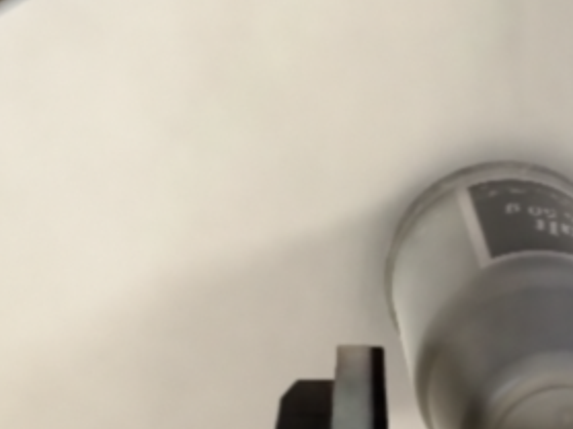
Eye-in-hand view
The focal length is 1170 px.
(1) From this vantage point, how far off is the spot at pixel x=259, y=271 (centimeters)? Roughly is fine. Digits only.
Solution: 23
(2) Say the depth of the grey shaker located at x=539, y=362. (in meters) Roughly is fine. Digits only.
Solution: 0.15
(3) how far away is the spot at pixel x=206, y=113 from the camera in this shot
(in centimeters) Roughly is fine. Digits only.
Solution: 22
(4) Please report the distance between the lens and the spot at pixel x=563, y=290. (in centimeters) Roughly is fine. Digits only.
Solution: 17
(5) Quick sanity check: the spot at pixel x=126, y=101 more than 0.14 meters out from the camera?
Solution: yes
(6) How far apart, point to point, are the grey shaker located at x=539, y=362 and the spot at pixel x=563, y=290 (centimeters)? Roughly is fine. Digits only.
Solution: 2
